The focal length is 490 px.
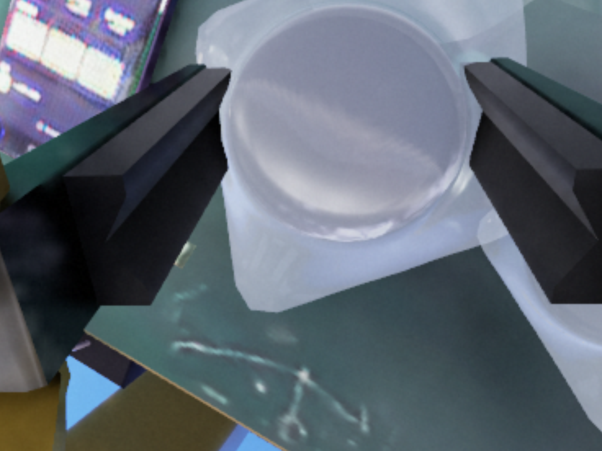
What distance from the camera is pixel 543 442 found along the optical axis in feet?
0.62

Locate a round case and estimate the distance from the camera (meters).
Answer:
[359,79], 0.103 meters

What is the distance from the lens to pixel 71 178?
6.3cm

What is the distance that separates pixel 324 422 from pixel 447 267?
0.09m

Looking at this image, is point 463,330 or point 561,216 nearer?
point 561,216

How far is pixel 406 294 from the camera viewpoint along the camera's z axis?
193 millimetres

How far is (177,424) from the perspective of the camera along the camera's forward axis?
2.192 feet

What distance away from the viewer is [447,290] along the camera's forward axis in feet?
0.62

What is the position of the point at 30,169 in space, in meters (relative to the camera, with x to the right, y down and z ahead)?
(-0.033, -0.007, 0.063)

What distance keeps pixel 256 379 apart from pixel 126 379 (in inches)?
3.57

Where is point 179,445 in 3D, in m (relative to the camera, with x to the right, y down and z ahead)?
(-0.146, 0.265, 0.640)

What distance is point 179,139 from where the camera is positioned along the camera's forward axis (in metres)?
0.08

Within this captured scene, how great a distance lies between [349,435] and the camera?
214 millimetres

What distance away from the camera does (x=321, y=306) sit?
0.675 ft

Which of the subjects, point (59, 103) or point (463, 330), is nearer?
point (463, 330)

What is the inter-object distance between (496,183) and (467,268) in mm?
100

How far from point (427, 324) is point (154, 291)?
142 mm
